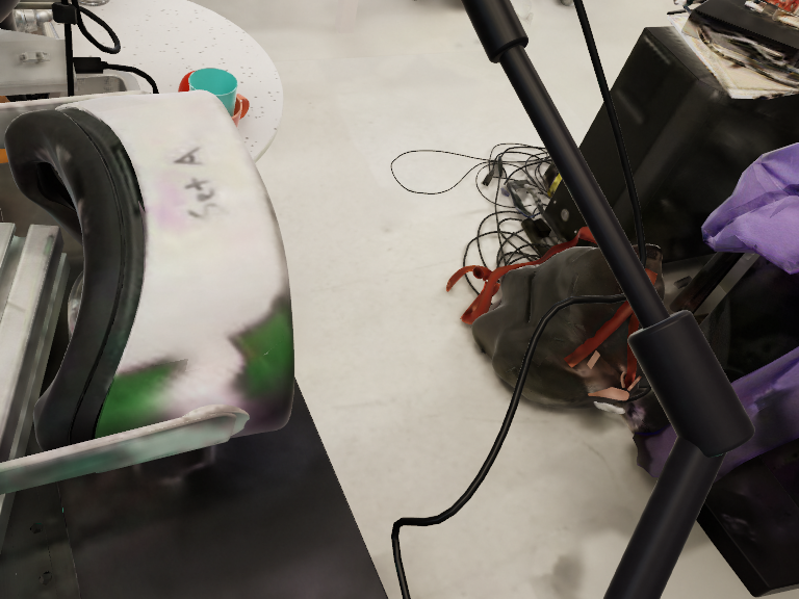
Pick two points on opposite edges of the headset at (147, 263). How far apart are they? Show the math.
Actual size ~ 16.7 cm
Edges: (147, 91), (147, 461)
Apparent size = 461 - 91 = 370 px
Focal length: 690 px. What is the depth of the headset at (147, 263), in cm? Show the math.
Depth = focal length * actual size / apparent size = 690 * 16.7 / 370 = 31.1 cm
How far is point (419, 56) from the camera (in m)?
2.009
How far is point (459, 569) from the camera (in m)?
1.083
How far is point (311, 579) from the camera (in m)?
0.354
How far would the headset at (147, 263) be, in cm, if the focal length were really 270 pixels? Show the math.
Depth = focal length * actual size / apparent size = 270 * 16.7 / 370 = 12.2 cm
